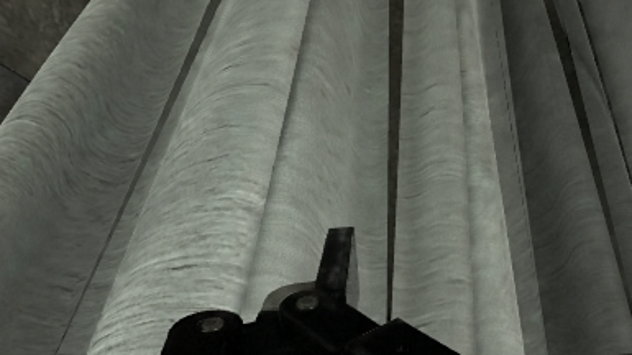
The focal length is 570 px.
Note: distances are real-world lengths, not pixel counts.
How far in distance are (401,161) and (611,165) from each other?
0.24 meters

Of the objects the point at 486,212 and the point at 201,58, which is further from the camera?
the point at 201,58

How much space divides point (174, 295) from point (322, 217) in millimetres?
126

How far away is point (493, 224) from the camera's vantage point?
1.532ft

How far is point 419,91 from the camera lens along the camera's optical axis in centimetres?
60.0

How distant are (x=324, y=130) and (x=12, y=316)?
282mm

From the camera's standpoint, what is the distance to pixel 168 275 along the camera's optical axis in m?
0.36

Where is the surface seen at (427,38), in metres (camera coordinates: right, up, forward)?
(0.126, 0.152, 0.648)

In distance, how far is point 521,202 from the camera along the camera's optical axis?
2.019 feet

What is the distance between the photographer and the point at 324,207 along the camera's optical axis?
435mm

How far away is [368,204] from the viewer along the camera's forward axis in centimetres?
51.2

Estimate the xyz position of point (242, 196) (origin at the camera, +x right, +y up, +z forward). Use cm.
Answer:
(-4.9, -1.4, 39.4)

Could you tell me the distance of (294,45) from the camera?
0.51 meters

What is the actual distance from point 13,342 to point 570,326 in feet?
1.54

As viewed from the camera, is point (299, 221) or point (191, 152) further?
point (191, 152)

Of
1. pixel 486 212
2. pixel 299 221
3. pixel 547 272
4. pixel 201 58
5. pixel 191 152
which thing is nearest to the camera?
pixel 299 221

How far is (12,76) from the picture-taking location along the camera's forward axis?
172.8cm

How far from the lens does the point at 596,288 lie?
1.622 ft

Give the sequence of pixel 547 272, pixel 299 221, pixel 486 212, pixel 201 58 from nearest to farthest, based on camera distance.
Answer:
pixel 299 221, pixel 486 212, pixel 547 272, pixel 201 58

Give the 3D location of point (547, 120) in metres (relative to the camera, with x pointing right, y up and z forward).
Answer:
(0.278, 0.067, 0.673)

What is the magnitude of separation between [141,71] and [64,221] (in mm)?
222

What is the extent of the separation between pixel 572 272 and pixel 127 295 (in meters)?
0.40
